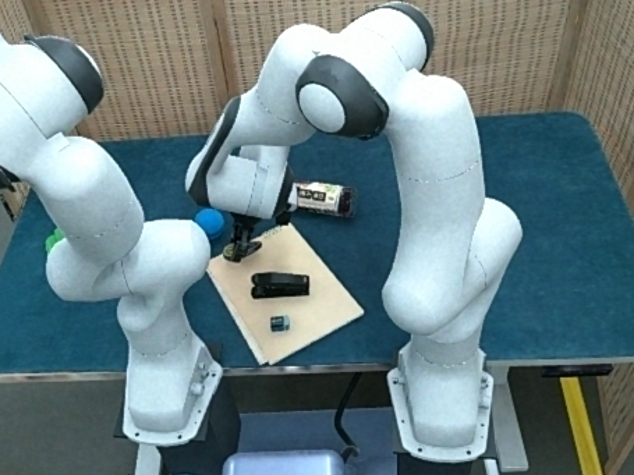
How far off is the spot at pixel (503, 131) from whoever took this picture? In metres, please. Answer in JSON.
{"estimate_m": 1.72}
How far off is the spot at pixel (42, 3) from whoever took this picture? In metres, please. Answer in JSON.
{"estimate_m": 1.80}
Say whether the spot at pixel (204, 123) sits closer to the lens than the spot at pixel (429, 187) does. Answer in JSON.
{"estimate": false}
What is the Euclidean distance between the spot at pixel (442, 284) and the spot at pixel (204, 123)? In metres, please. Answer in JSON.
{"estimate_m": 1.34}
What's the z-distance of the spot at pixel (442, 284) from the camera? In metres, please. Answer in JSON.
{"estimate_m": 0.94}
